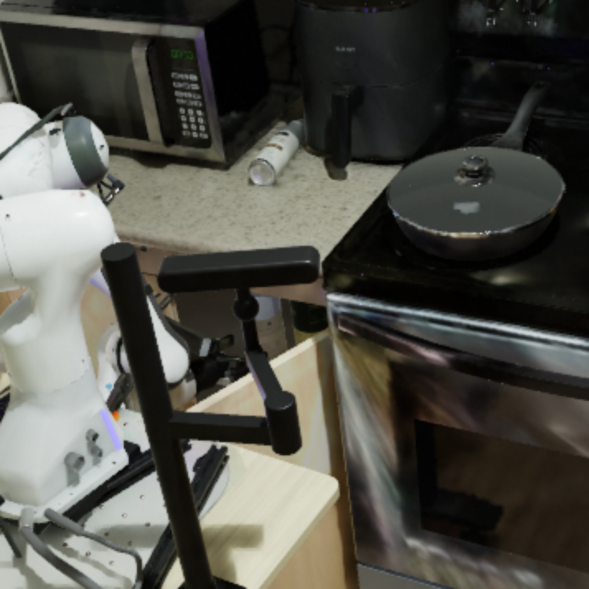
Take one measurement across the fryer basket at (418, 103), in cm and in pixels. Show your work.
Physical span ≈ 25.9 cm
Edges: (303, 122), (445, 112)
Apparent span = sqrt((445 - 303)^2 + (122 - 112)^2) = 142 px
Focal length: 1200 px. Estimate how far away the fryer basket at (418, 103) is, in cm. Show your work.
Distance = focal length * physical span / apparent span = 1200 * 25.9 / 142 = 218.9 cm
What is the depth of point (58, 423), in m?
1.586
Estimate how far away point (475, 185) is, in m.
1.778
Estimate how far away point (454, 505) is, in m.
2.019
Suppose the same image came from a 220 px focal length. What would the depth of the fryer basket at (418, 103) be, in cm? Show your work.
Distance = focal length * physical span / apparent span = 220 * 25.9 / 142 = 40.1 cm
